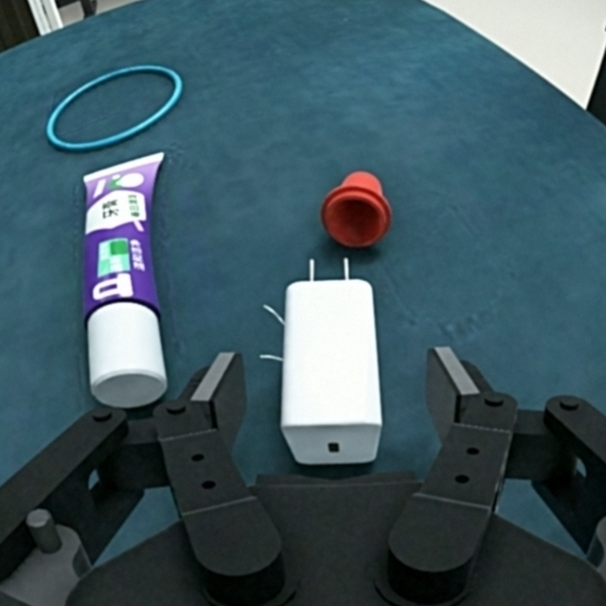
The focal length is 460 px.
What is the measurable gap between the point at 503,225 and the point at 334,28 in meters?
0.27

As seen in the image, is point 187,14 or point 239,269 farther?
point 187,14

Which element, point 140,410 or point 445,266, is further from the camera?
point 445,266

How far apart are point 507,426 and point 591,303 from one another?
0.14 metres

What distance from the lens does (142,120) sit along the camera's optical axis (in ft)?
1.01

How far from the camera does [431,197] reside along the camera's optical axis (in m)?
0.24

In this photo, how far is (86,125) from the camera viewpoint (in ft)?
1.04

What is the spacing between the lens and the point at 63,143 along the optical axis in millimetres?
298

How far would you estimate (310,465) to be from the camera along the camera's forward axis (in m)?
0.17

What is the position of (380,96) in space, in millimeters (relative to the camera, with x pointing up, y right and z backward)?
(145, 54, -299)

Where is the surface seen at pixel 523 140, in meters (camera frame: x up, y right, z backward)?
(0.104, 0.144, -0.263)

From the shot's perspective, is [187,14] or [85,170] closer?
[85,170]

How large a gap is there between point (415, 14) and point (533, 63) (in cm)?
159.4

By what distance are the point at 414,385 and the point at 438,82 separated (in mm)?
241

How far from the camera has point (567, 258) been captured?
20.9cm

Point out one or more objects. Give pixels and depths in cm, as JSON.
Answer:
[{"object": "white adapter", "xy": [340, 397], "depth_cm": 13.1}, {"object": "light blue ring", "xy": [178, 85], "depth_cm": 32.4}, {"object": "small red cup", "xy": [371, 219], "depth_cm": 22.7}]

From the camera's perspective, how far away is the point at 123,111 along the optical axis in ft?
1.05

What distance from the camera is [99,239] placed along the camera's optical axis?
8.13 inches
